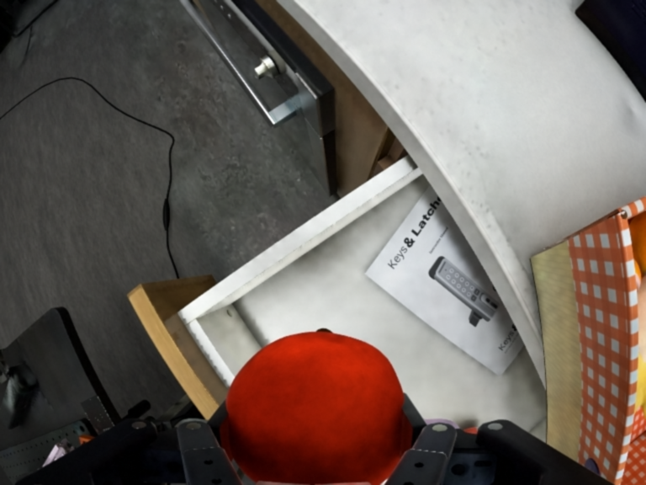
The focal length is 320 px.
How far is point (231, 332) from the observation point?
0.970 ft

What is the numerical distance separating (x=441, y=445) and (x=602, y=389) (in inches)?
3.52

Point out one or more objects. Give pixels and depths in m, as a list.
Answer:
- oven door [287, 110]: 0.479 m
- oven knob [274, 72]: 0.385 m

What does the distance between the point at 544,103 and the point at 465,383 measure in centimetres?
30.3

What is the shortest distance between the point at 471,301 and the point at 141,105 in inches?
55.00

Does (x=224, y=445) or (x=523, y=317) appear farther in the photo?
(x=523, y=317)

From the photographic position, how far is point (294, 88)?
379 millimetres

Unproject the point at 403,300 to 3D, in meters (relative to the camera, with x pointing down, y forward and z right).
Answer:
(0.060, 0.322, 0.084)

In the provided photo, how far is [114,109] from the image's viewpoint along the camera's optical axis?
1138 millimetres

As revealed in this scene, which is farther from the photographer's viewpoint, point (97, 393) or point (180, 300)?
point (97, 393)

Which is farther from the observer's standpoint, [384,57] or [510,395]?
[510,395]

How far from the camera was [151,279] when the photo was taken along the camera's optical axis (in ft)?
3.58

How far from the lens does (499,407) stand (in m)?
0.32

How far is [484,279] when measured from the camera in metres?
0.33

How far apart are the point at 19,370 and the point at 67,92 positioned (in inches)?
61.67

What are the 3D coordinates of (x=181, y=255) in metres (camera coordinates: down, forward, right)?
(0.047, 1.087, -0.516)

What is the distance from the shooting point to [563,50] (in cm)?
17.5

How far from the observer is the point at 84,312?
1.10 metres
